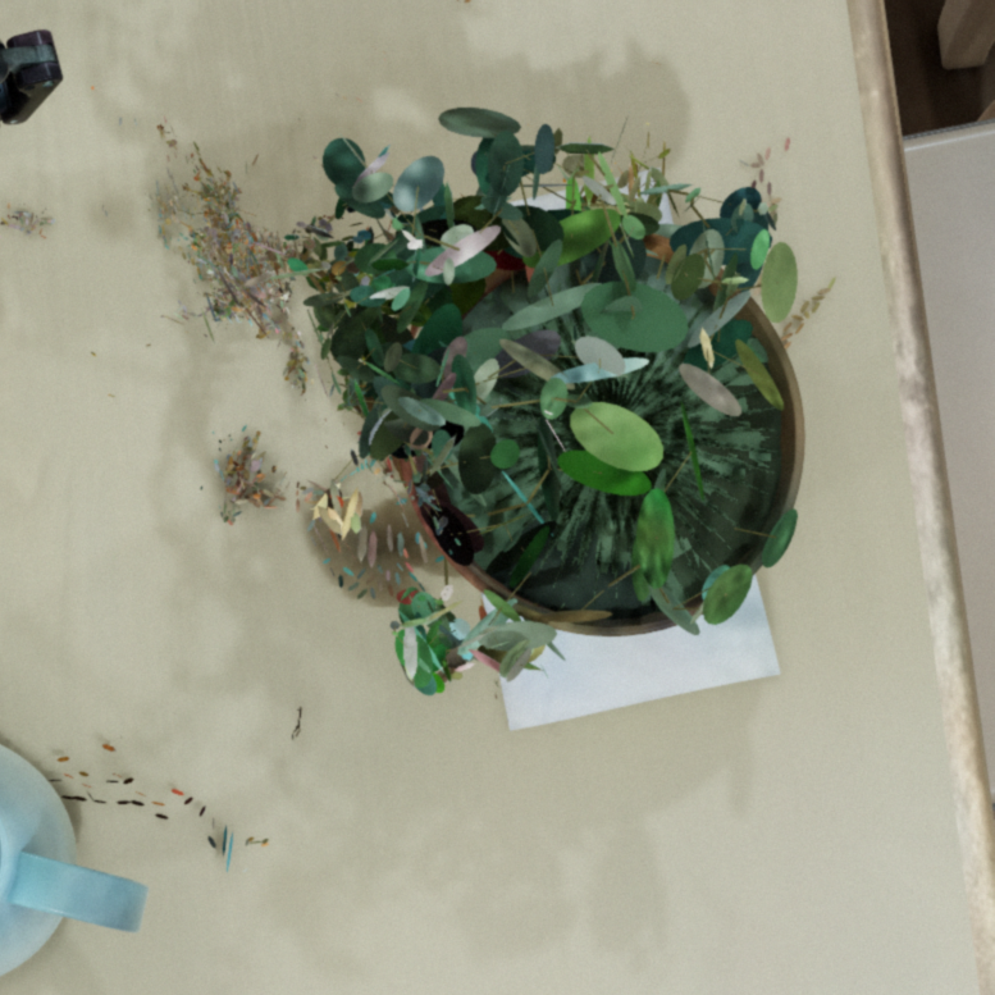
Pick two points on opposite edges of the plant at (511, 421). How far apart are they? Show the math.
True size ≈ 28.9 cm
Edge pixels: (450, 109), (557, 655)
Apparent size = √((557 - 450)² + (655 - 109)²) = 556 px
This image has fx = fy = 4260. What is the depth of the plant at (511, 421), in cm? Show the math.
Depth = focal length · true size / apparent size = 4260 · 28.9 / 556 = 221.4 cm
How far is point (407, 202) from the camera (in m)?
2.048
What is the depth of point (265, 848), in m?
2.270
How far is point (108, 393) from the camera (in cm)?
227.9
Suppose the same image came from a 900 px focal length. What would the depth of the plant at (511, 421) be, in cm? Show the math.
Depth = focal length · true size / apparent size = 900 · 28.9 / 556 = 46.8 cm
